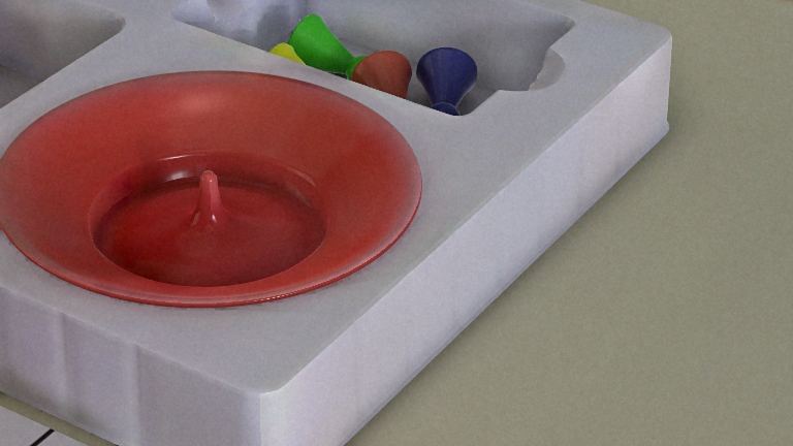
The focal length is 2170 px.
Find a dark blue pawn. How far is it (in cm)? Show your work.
Position in the image: (439, 83)
Opposite edges: (431, 104), (458, 49)
Span in the image = sqrt((458 - 431)**2 + (104 - 49)**2) = 61 px
Physical span ~ 1.7 cm
Distance from the camera = focal length * physical span / span in the image = 2170 * 1.7 / 61 = 60.5 cm
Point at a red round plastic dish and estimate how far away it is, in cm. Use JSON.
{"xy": [126, 208], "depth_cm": 54.0}
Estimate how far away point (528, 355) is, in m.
0.52
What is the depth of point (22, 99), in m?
0.55
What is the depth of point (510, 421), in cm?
49.4
